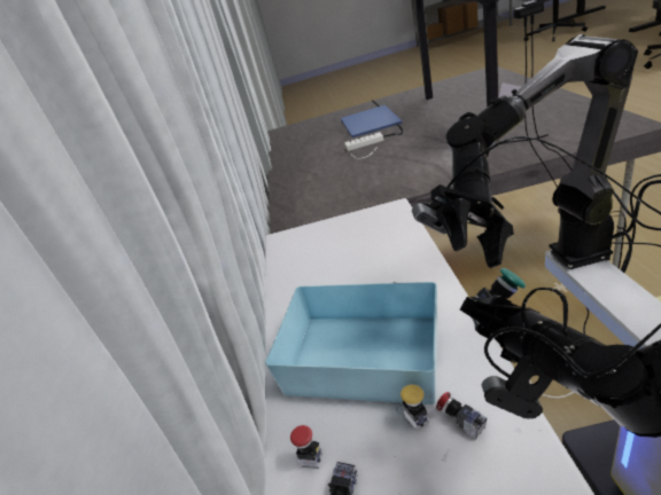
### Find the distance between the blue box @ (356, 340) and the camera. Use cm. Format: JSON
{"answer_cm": 96.5}

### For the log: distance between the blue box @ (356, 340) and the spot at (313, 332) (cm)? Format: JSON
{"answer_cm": 10.7}

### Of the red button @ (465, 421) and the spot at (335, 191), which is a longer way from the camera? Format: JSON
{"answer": "spot at (335, 191)"}

